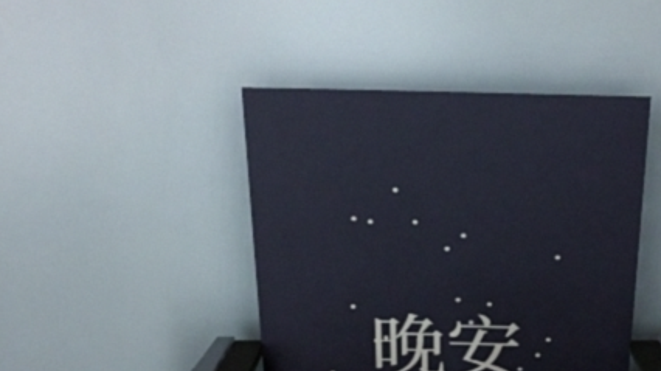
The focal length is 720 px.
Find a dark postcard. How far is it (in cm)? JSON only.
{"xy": [494, 295], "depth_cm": 17.8}
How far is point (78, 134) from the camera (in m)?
0.184
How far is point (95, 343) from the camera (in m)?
0.201
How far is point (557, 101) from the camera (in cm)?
16.4
